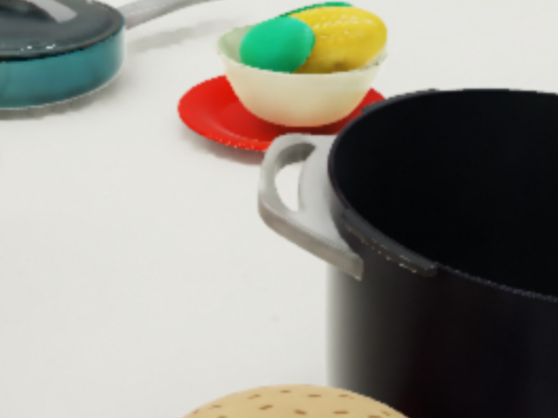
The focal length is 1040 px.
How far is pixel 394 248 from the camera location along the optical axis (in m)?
0.23

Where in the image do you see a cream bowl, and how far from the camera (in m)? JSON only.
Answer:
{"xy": [265, 98], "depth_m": 0.471}

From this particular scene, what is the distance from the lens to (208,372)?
332 mm

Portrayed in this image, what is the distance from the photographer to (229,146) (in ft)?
1.59

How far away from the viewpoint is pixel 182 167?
464 millimetres

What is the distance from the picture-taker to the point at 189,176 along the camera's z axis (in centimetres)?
45.7

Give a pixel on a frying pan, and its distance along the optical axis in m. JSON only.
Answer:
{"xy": [51, 79], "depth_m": 0.514}

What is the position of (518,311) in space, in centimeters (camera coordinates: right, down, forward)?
(4.9, 2.1, 21.8)

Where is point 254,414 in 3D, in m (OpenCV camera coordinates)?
(-0.005, 0.041, 0.210)

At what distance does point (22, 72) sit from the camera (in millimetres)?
507

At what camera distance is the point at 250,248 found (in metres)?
0.40

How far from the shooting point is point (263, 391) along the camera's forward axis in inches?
8.68

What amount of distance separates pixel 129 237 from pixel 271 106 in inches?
4.09
